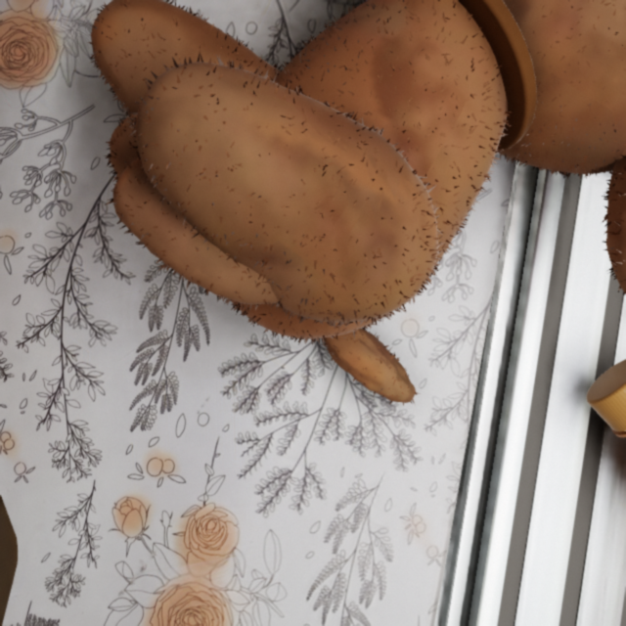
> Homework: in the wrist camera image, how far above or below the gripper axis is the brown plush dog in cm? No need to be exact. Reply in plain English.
1 centimeter up in the tool frame.
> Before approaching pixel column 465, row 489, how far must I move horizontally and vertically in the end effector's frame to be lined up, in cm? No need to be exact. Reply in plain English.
Go 8 centimeters right and 18 centimeters down.
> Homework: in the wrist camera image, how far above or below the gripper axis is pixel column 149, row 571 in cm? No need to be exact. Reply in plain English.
19 centimeters down in the tool frame.
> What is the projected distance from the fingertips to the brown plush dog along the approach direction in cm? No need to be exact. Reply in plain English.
The brown plush dog is 12 centimeters ahead.
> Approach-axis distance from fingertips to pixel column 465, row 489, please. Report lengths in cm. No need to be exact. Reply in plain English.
I'd say 17 centimeters.
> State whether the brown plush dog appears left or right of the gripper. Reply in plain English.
I'm going with right.
